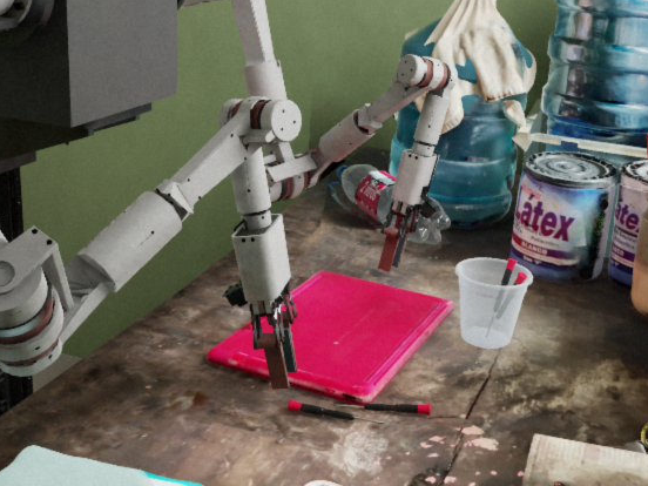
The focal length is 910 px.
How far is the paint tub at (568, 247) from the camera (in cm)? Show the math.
Physical size ≈ 16.7 cm
Edges: (514, 221), (607, 237)
Size in the image = √((607 - 514)² + (237 - 221)²) = 94 px
Distance = focal length · physical size / size in the image = 910 · 16.7 / 94 = 161.7 cm
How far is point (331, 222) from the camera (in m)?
1.809
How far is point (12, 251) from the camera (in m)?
0.745
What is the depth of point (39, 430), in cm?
107.0
